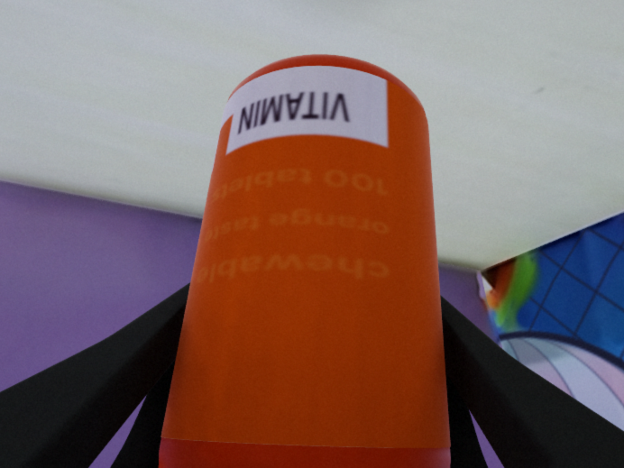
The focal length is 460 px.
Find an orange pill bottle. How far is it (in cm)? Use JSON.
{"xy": [345, 372], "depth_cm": 7.0}
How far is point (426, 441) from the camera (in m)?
0.073
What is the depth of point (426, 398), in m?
0.076
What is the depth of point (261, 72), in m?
0.102
